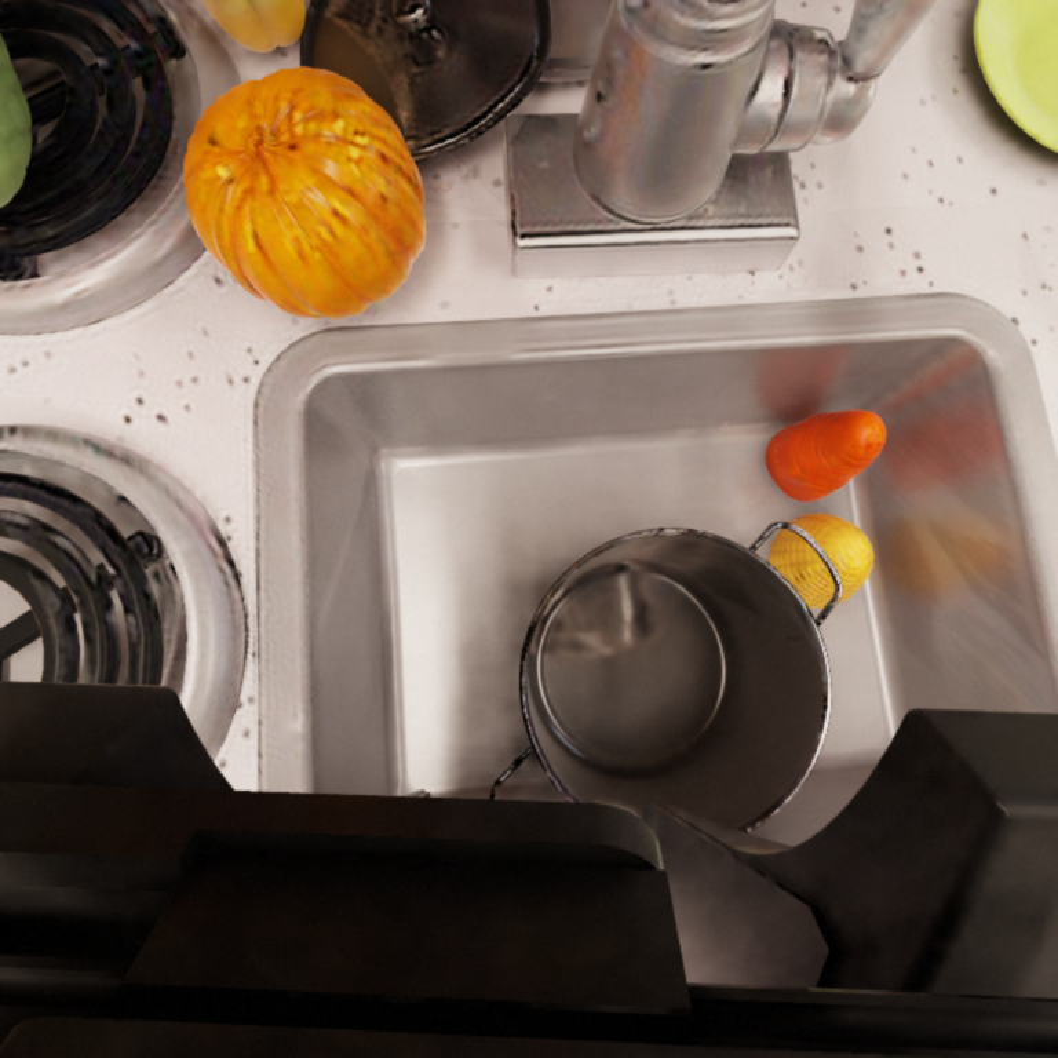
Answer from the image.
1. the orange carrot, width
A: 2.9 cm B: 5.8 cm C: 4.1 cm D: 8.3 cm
A
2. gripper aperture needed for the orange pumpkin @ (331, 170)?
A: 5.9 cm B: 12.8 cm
A
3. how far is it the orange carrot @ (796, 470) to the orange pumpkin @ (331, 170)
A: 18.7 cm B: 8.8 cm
A
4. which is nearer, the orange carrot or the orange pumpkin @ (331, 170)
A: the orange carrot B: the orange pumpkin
B
